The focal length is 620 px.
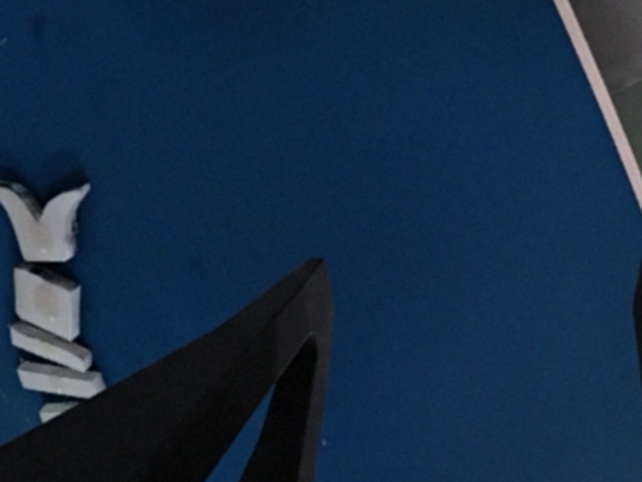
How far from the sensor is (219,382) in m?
0.074

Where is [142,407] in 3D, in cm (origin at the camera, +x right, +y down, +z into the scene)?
(-2.1, 1.9, 6.8)

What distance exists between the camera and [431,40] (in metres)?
0.158

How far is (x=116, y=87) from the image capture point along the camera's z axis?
18.6 centimetres

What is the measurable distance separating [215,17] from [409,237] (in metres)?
0.085

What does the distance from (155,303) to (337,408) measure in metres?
0.070

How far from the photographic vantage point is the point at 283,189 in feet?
0.599

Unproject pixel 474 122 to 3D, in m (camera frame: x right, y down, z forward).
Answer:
(0.041, -0.032, 0.162)

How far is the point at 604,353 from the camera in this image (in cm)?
17.6

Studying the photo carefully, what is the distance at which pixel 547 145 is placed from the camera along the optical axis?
0.523 ft

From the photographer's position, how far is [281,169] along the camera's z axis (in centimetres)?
18.1

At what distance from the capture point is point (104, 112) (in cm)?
19.0

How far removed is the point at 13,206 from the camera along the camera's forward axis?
0.667ft

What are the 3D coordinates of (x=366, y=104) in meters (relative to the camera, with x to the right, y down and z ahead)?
(0.012, -0.037, 0.168)
